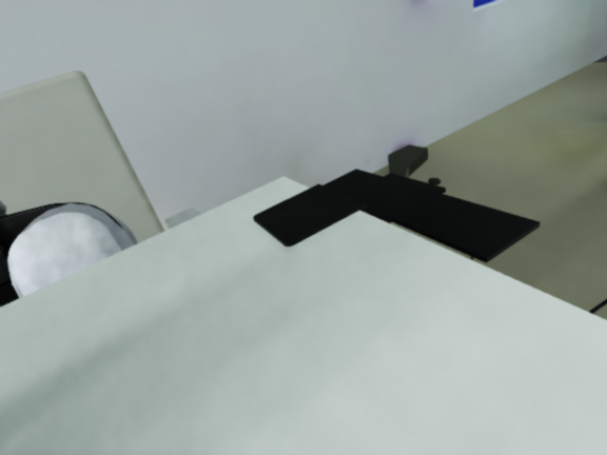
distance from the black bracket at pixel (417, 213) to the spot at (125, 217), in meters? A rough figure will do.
0.74 m
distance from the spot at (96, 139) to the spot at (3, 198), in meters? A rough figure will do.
0.22 m
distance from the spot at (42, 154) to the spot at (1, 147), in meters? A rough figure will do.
0.07 m
